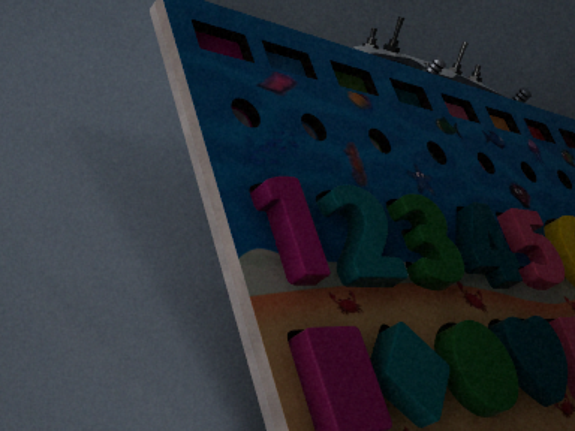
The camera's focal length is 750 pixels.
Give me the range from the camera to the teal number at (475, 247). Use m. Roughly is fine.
0.29 m

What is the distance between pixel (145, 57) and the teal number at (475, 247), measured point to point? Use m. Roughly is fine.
0.22 m

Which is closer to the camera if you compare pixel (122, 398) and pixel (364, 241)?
pixel (122, 398)

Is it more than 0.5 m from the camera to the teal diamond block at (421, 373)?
no

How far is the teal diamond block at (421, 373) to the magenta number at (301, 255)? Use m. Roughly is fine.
0.05 m

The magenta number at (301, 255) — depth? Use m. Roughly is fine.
0.23 m

